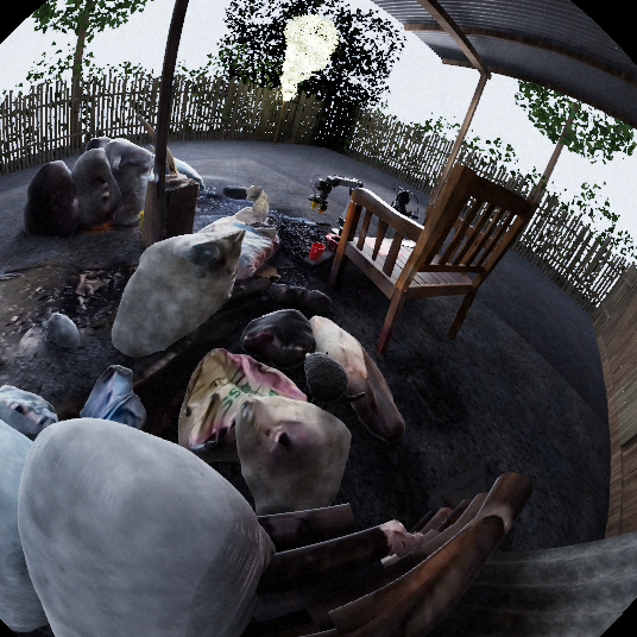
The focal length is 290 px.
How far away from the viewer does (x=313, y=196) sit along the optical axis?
1.832 meters

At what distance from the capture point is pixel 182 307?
3.276 ft

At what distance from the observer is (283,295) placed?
54.71 inches

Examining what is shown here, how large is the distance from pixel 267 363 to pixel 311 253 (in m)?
0.862

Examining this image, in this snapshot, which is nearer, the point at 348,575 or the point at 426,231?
the point at 348,575

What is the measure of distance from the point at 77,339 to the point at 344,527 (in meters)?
1.149

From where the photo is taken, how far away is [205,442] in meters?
0.702

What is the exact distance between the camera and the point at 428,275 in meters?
1.368

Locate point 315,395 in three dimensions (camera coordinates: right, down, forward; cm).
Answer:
(-0.8, 21.1, 78.1)

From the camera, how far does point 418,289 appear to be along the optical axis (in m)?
1.244

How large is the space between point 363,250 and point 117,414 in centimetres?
126.3

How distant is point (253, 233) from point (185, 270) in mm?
621

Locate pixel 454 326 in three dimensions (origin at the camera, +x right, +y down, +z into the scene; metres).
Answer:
(0.798, 0.039, 1.579)

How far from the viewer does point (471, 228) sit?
1383 millimetres

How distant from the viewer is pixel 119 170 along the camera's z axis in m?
1.420

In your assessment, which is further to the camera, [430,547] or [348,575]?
[430,547]

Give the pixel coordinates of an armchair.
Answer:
[452,278]
